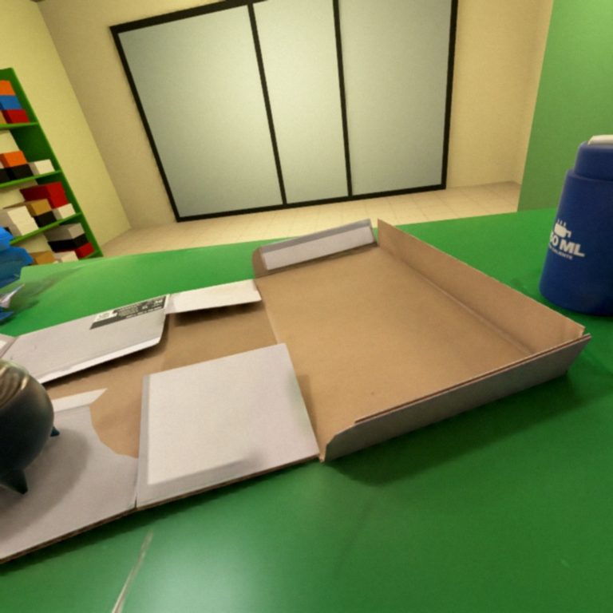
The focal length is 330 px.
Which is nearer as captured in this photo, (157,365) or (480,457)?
(480,457)

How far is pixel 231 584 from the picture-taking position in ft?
0.555

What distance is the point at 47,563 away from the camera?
19.1 centimetres

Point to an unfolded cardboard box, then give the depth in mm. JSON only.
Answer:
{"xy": [318, 334], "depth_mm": 341}

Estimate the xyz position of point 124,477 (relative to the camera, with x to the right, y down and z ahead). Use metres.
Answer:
(-0.119, 0.112, 0.219)

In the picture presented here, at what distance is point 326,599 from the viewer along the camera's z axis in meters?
0.159

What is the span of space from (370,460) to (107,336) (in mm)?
318

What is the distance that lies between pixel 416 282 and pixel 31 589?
400mm

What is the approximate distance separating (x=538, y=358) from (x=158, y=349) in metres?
0.330

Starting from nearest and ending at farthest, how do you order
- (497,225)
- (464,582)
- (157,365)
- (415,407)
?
(464,582)
(415,407)
(157,365)
(497,225)

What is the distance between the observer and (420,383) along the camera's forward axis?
26.4 centimetres

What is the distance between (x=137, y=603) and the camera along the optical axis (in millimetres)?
168

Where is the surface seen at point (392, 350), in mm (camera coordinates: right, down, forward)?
(78, 39, 304)

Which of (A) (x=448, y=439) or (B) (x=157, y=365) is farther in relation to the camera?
(B) (x=157, y=365)

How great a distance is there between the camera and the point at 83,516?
19.9cm

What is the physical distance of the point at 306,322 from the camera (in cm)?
36.2

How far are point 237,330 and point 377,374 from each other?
0.163 m

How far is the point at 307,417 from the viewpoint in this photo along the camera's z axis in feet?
0.779
